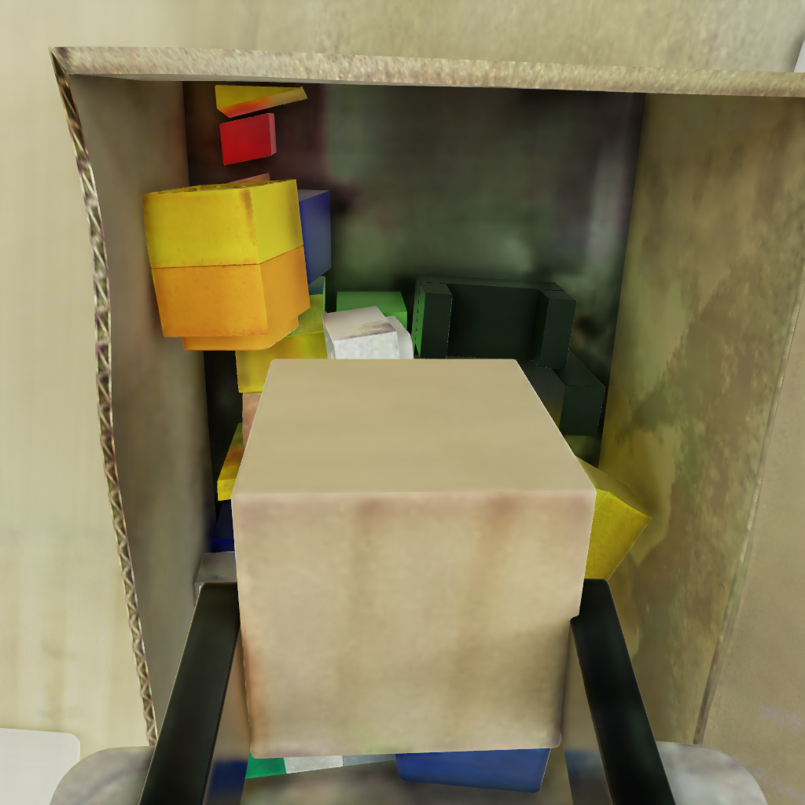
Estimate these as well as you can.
Q: quick check: the red brick at (248,140) left or right of the tool tip
Reply in plain English.
A: Left, as far as I can tell.
Q: Could you tell me the side and height adjustment to line the gripper up with the yellow toy block at (265,97)? Reply in plain English.
A: 1.7 inches left and 2.1 inches up, roughly.
Q: In the approach direction, what's the distance between the fingertips and the yellow toy block at (265,97)? Reply in plain English.
A: Roughly 6.0 inches ahead of the tips.
Q: How much lateral travel brings the tool tip in line with the dark block at (571,398)? Reply in plain English.
A: 2.1 inches right, roughly.
Q: How far do you have to raise or lower the gripper, in its own frame, to point straight at the red brick at (248,140)? Reply in plain English.
A: It's 1.6 inches up.
Q: What's the z-distance of the dark block at (571,398) from the camera? Reply in plain English.
A: Maybe 9.4 inches.
Q: how far away is the red brick at (248,140) from the camera in this shot
Reply in plain English.
A: I'd say 8.8 inches.
